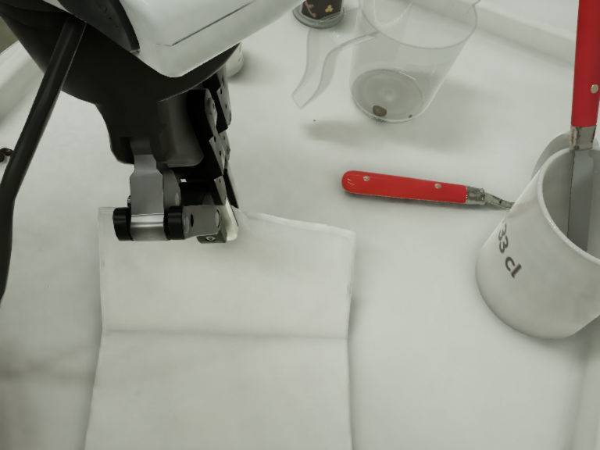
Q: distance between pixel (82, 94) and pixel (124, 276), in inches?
6.5
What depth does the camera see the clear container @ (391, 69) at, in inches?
16.2
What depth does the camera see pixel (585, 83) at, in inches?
12.8
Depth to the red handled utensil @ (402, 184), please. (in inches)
16.7
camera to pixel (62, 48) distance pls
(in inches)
6.2
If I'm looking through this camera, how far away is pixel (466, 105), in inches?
19.2
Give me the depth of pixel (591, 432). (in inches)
13.4
